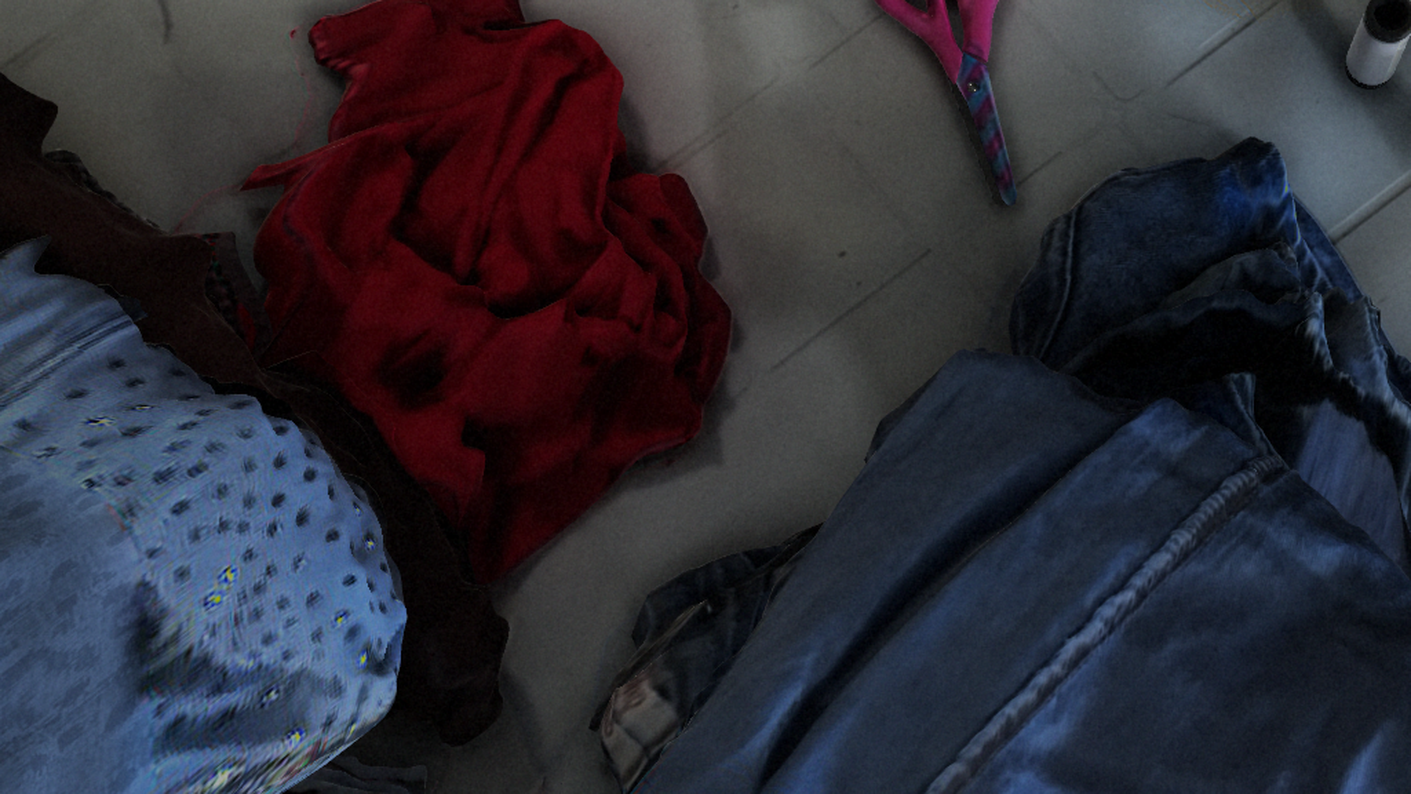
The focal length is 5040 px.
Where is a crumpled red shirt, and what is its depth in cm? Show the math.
Location: (481, 334)
Edges: (308, 42), (625, 472)
Span in the image = √((625 - 308)² + (472 - 42)²) = 534 px
True span ≈ 21.6 cm
Distance from the camera = focal length × true span / span in the image = 5040 × 21.6 / 534 = 203.9 cm
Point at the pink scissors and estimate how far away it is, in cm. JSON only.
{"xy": [1002, 188], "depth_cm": 200.3}
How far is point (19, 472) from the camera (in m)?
1.815
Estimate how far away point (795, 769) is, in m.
1.804
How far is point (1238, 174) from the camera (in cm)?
197.9
